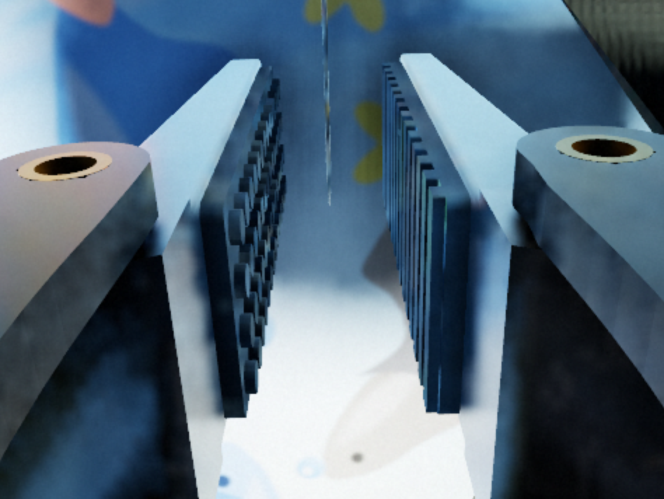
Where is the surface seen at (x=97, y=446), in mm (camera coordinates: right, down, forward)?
(-17, 14, 50)

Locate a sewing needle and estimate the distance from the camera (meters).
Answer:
[325,31], 0.114 meters

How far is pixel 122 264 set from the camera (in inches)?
1.63

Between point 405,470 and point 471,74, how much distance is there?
0.281ft

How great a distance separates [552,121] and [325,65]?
40 millimetres

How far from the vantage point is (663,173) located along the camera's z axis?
42 millimetres

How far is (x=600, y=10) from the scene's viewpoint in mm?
81

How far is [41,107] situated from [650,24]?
0.310 ft

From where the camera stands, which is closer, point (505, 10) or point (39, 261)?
point (39, 261)

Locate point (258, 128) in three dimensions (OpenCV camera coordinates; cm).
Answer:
(-0.9, -1.5, 8.6)

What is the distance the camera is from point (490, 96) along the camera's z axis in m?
0.120

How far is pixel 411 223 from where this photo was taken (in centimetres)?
7.5

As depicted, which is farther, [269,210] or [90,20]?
[90,20]

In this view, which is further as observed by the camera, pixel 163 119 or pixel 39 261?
pixel 163 119

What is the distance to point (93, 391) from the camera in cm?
4.8

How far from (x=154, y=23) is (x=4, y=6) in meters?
0.024

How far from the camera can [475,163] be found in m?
0.062

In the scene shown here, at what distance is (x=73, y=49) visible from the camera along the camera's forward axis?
0.383 ft
